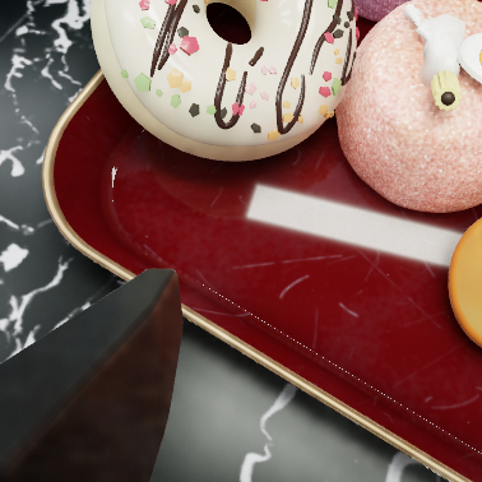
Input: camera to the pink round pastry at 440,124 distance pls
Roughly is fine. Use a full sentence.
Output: From where the picture was taken, the pink round pastry at 440,124 is about 17 cm away.
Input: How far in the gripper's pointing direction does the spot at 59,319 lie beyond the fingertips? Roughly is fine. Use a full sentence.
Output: The gripper's remaining advance to be level with the spot at 59,319 is 7 cm.
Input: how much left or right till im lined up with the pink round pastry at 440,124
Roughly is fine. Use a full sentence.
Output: Laterally, the pink round pastry at 440,124 lies away from the gripper tips by 2 cm right.
